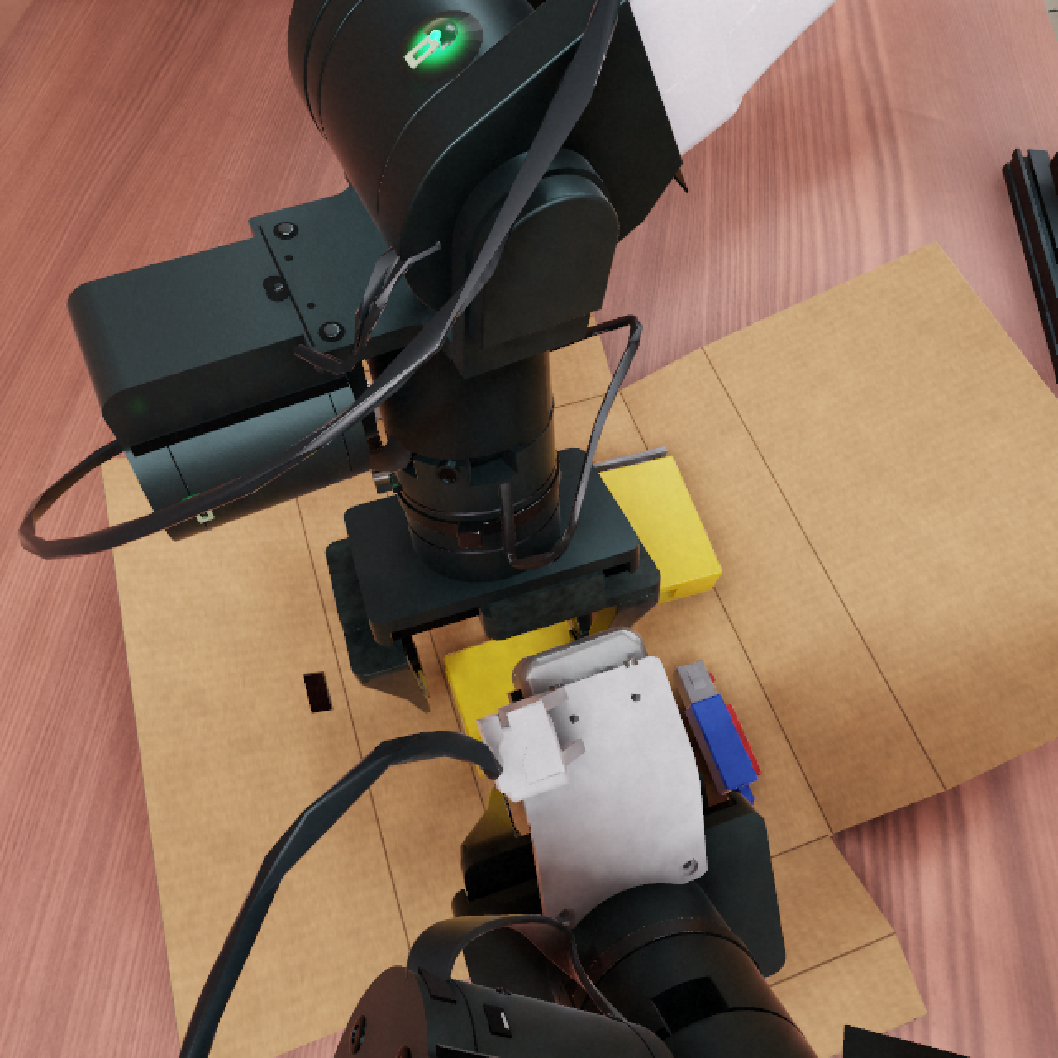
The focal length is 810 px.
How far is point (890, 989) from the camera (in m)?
0.32
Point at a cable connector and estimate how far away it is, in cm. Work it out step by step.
Pixel: (705, 708)
Edge pixels: (697, 743), (740, 725)
Span in pixels = sqrt((740 - 697)^2 + (743 - 725)^2) = 47 px
Real span: about 2.1 cm
Depth = focal length * real span / span in pixels = 810 * 2.1 / 47 = 36.2 cm
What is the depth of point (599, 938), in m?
0.23
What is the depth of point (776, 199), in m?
0.57
